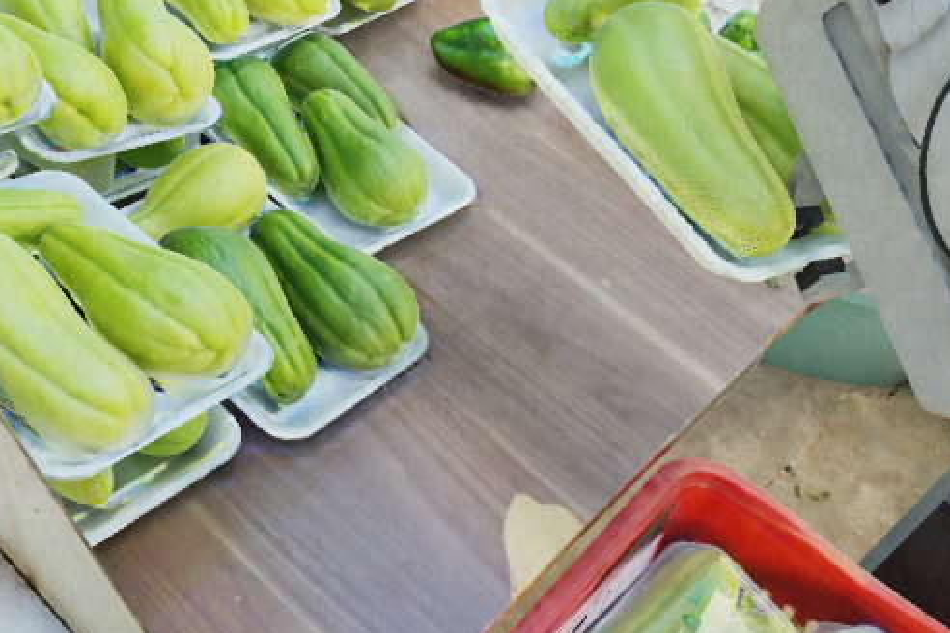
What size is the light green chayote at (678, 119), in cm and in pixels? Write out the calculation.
Physical size ≈ 13.2 cm
Edge pixels: (623, 7), (745, 256)
Size in the image = sqrt((745 - 623)^2 + (256 - 7)^2) = 277 px
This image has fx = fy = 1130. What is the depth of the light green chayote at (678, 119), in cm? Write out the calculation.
Distance = focal length * physical size / size in the image = 1130 * 13.2 / 277 = 53.8 cm
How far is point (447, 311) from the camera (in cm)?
75.6
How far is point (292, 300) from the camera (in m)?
0.681
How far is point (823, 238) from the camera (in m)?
0.559
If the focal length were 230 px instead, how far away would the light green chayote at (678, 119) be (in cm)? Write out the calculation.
Distance = focal length * physical size / size in the image = 230 * 13.2 / 277 = 11.0 cm
